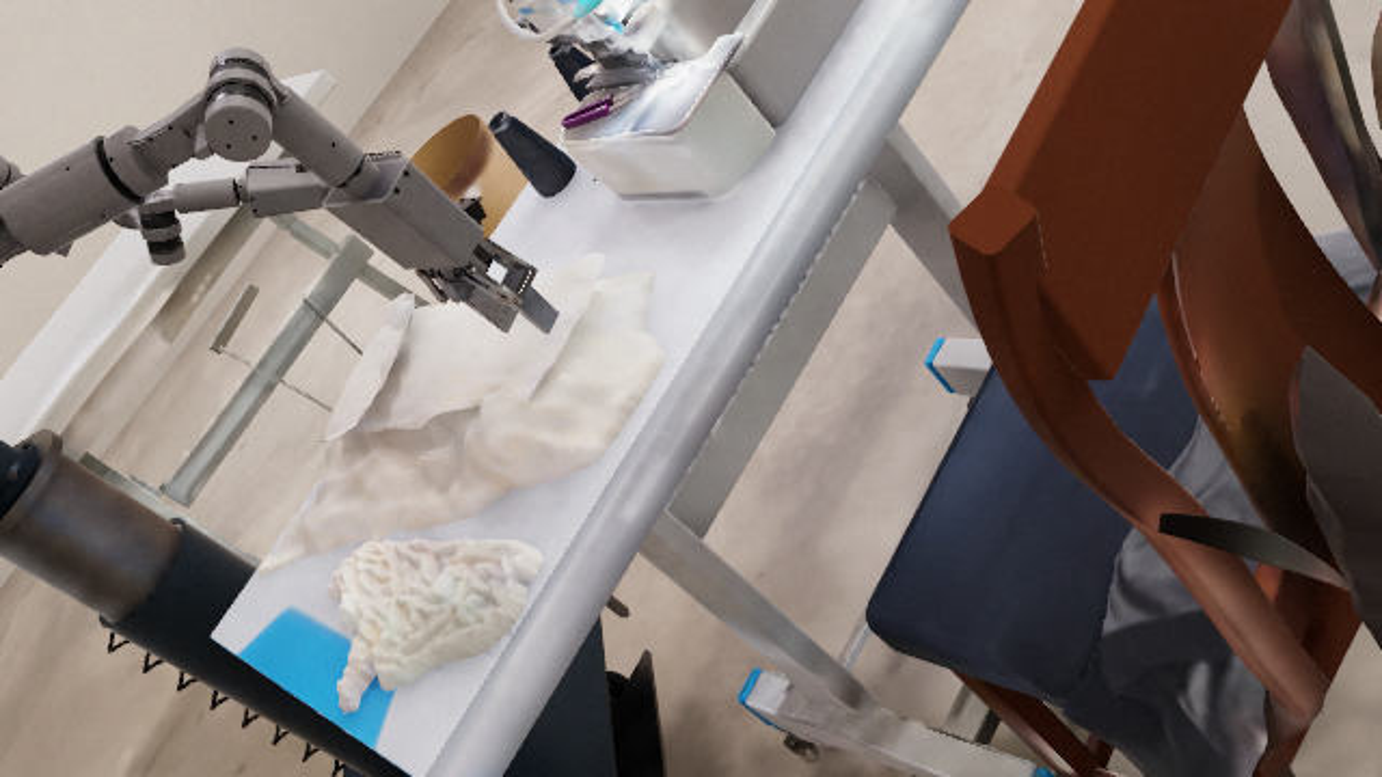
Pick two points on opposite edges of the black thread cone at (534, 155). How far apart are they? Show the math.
Real size: about 11.5 cm
Edges: (494, 115), (565, 186)
Apparent size = sqrt((565 - 494)^2 + (186 - 115)^2) = 100 px
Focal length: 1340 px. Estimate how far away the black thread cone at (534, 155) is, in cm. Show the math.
Distance from the camera = focal length * real size / apparent size = 1340 * 11.5 / 100 = 154.1 cm
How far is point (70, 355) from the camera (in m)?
2.748
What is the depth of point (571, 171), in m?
1.574
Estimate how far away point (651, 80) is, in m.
1.340
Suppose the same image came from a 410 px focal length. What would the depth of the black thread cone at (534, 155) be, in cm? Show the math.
Distance from the camera = focal length * real size / apparent size = 410 * 11.5 / 100 = 47.1 cm
